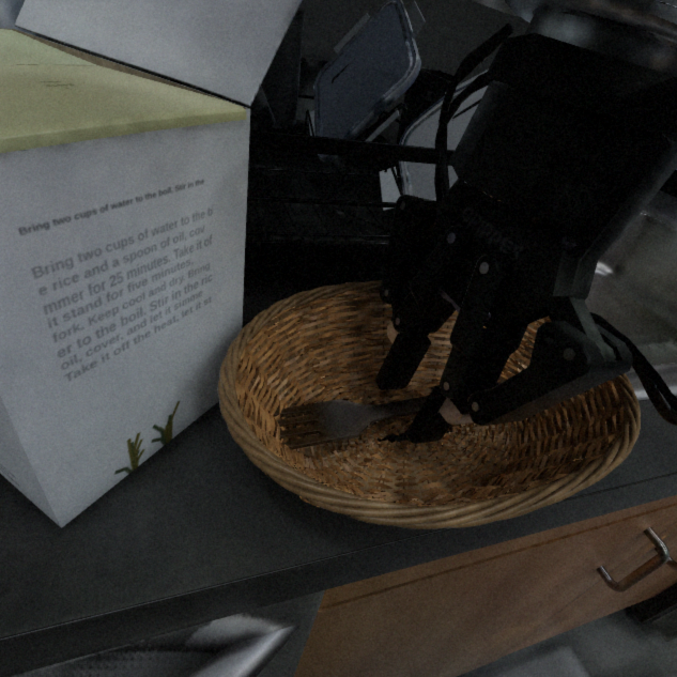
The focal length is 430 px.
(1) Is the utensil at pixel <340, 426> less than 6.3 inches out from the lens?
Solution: no
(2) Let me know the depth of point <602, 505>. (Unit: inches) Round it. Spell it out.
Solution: eleven inches
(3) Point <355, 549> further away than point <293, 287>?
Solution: no
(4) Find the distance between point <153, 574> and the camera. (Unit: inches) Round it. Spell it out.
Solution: seven inches
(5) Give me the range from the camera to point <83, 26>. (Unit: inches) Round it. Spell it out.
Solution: eight inches
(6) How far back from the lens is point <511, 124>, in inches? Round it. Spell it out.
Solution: six inches
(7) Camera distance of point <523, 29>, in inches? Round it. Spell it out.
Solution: twenty-six inches
